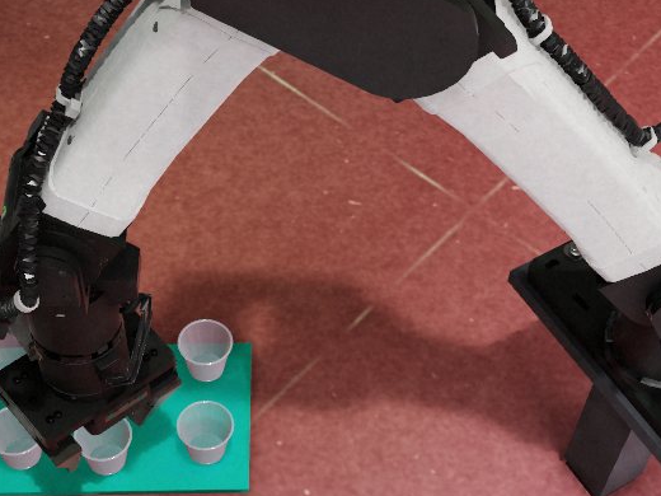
what is distance of the point at (497, 135) to the camera
A: 34.2 cm
B: 66.4 cm
C: 128.9 cm
D: 250.3 cm
B

Of the clear cup at pixel (209, 429) and the point at (446, 216), which lies nearer to the camera?
A: the point at (446, 216)
B: the clear cup at pixel (209, 429)
B

Estimate the camera's range to the point at (379, 40).
A: 58.6 cm
B: 25.7 cm
C: 38.8 cm
D: 88.5 cm
A

Report the depth value at the point at (275, 422).
A: 62.0 cm
B: 100.9 cm
C: 164.2 cm
D: 267.2 cm
B

How far off is the point at (31, 349) from whoever took this picture?
A: 48.2 cm
B: 87.4 cm
C: 158.5 cm
D: 287.3 cm
B

What depth would a depth sensor at the camera report for the point at (233, 356)?
A: 151.3 cm
B: 221.1 cm
C: 103.5 cm
D: 70.9 cm
C

